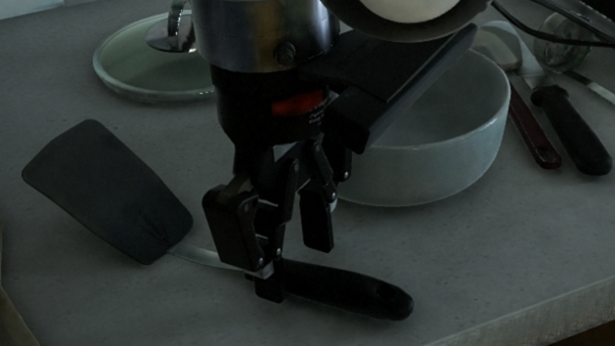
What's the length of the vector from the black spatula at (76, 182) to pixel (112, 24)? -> roughly 0.361 m
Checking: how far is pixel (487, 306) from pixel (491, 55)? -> My estimate is 0.345 m.
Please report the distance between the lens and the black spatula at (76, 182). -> I'd estimate 0.872 m.
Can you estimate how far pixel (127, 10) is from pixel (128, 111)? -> My estimate is 0.211 m.
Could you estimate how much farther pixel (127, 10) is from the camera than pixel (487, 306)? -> It's 0.426 m farther away.
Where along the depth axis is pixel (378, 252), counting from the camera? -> 0.857 m.
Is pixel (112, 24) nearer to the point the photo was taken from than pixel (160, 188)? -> no
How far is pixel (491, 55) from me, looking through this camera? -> It's roughly 1.080 m from the lens.
